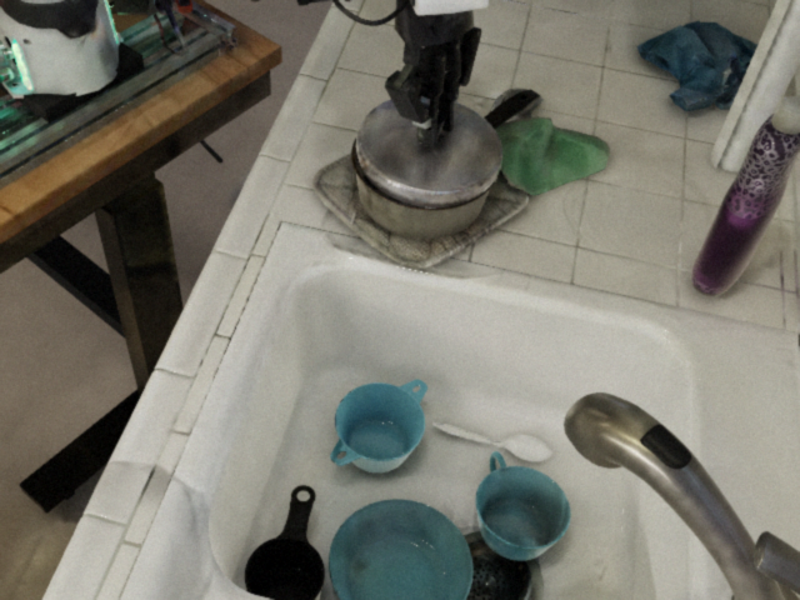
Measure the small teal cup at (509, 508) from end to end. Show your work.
Actual size ≈ 10.0 cm
Edge pixels: (476, 492), (563, 534)
Size in the image = sqrt((563 - 476)^2 + (534 - 492)^2) = 97 px
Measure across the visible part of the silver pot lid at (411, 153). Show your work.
Actual size ≈ 15.3 cm
Edge pixels: (356, 150), (502, 158)
Size in the image = sqrt((502 - 356)^2 + (158 - 150)^2) = 146 px
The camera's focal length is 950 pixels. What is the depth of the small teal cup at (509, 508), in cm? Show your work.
Depth = focal length * actual size / size in the image = 950 * 10.0 / 97 = 97.9 cm
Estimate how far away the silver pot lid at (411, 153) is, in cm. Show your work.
Depth = focal length * actual size / size in the image = 950 * 15.3 / 146 = 99.6 cm
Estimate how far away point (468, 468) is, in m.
1.09
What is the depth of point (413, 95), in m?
0.90
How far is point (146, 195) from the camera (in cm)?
146.4
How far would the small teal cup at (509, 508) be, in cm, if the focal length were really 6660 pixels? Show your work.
Depth = focal length * actual size / size in the image = 6660 * 10.0 / 97 = 686.6 cm
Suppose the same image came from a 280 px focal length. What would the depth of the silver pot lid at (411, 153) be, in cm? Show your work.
Depth = focal length * actual size / size in the image = 280 * 15.3 / 146 = 29.3 cm
